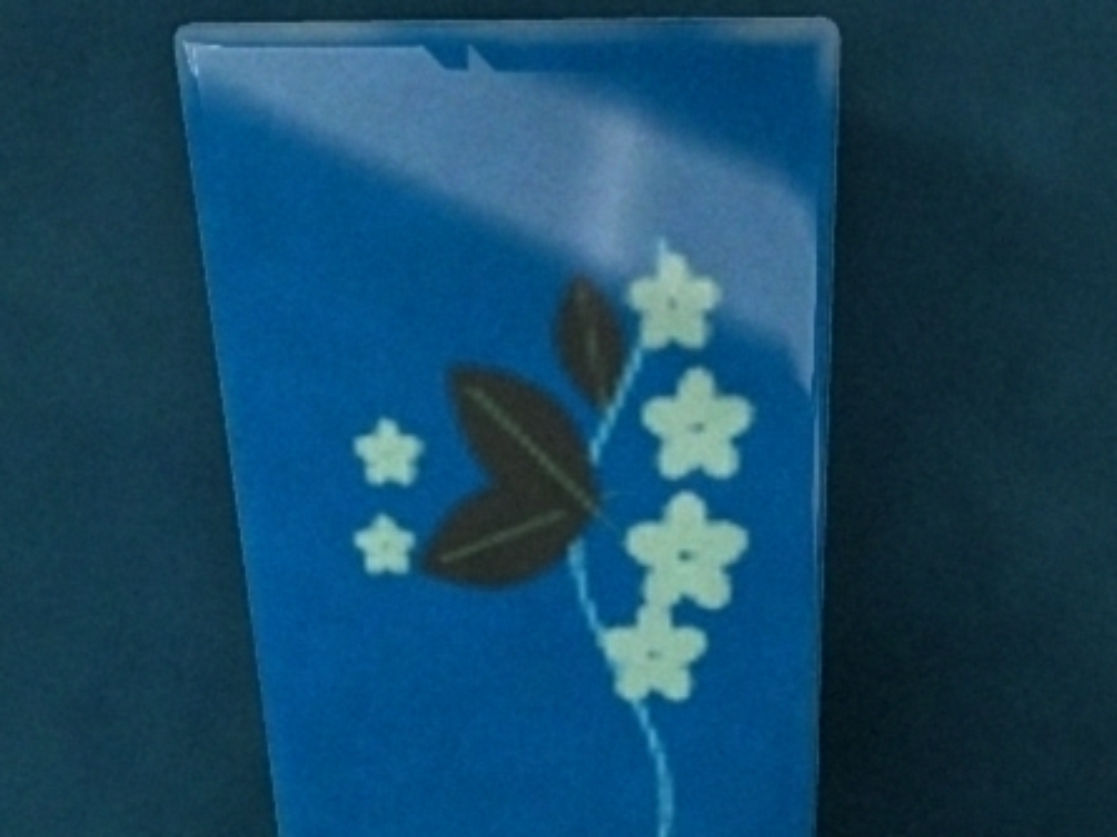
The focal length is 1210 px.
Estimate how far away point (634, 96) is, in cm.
9.3
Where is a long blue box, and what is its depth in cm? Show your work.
Position in the image: (504, 527)
Edges: (262, 699), (818, 699)
Span in the image = 818 - 262 = 556 px
Actual span ~ 5.0 cm
Distance from the camera = focal length * actual span / span in the image = 1210 * 5.0 / 556 = 10.9 cm
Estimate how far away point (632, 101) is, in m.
0.09
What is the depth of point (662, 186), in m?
0.10
